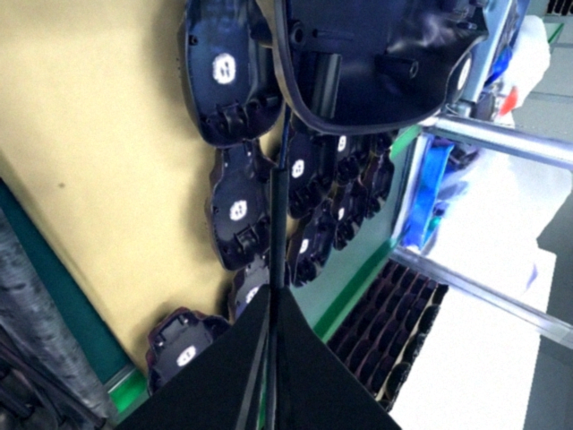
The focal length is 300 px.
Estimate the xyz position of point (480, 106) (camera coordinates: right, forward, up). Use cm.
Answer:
(47.5, 73.2, 26.7)

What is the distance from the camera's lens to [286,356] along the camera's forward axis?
0.063 metres

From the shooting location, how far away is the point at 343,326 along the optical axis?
0.847 meters

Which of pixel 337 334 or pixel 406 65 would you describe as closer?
pixel 406 65

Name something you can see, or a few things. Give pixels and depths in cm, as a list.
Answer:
- metal post (529,141): 58.2 cm
- blue parts bin (421,235): 96.4 cm
- dark rod (21,363): 18.3 cm

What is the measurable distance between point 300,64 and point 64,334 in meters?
0.215

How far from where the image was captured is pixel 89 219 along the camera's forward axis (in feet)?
0.646

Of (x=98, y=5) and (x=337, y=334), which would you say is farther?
(x=337, y=334)

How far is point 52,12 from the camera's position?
14.6 centimetres

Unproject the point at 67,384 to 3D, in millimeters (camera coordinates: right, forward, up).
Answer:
(-152, 208, -118)

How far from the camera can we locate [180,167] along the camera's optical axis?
0.236 m

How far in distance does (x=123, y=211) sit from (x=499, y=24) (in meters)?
0.787

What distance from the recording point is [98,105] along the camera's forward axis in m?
0.177

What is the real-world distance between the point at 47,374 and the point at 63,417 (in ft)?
0.145

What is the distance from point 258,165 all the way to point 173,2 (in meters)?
0.139

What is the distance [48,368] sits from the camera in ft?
0.651

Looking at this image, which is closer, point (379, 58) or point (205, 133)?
point (379, 58)

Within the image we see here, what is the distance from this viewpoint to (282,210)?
8.7cm
